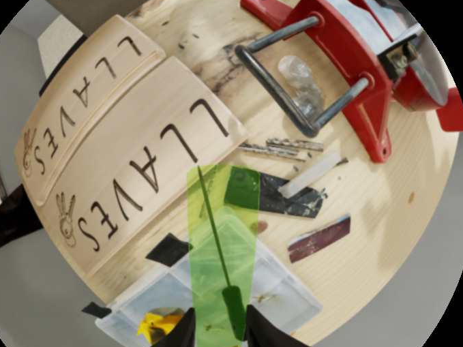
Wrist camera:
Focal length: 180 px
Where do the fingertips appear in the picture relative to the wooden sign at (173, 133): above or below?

below

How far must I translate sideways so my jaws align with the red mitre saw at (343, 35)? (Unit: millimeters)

123mm to the right

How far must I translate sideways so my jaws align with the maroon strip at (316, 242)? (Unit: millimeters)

129mm to the right

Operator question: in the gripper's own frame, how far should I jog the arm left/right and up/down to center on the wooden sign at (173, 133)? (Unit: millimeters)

44mm to the left and 121mm up

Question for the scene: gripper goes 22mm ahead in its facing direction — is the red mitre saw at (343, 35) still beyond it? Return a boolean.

true

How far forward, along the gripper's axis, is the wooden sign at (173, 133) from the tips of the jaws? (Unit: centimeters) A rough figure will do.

9cm

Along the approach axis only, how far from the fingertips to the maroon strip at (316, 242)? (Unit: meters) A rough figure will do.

0.11m

